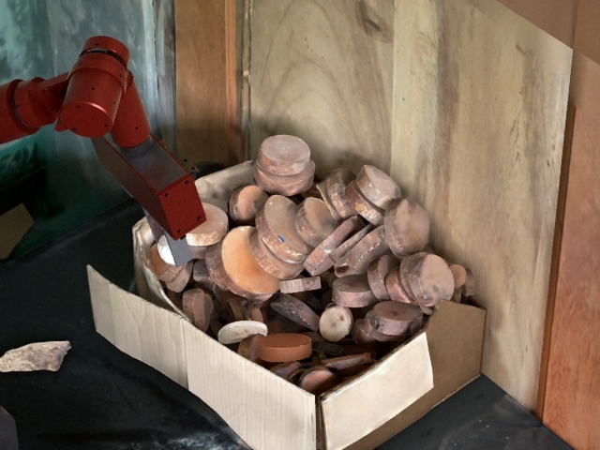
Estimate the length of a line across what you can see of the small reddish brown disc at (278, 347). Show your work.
True span ≈ 6.1 cm
Edge pixels: (257, 349), (311, 345)
Span in the image = sqrt((311 - 257)^2 + (349 - 345)^2) = 54 px
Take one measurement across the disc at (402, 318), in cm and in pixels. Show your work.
True span ≈ 5.8 cm
Edge pixels: (371, 318), (422, 318)
Span in the image = 422 - 371 = 51 px
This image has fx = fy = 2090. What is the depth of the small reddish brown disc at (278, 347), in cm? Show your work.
Depth = focal length * true span / span in the image = 2090 * 6.1 / 54 = 236.1 cm
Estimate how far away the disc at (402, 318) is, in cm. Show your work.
Depth = focal length * true span / span in the image = 2090 * 5.8 / 51 = 237.7 cm
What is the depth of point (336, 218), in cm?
249.6
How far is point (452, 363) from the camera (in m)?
2.441
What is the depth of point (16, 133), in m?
2.162
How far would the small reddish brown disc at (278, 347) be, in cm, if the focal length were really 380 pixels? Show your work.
Depth = focal length * true span / span in the image = 380 * 6.1 / 54 = 42.9 cm
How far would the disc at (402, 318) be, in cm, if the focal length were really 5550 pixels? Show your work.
Depth = focal length * true span / span in the image = 5550 * 5.8 / 51 = 631.2 cm
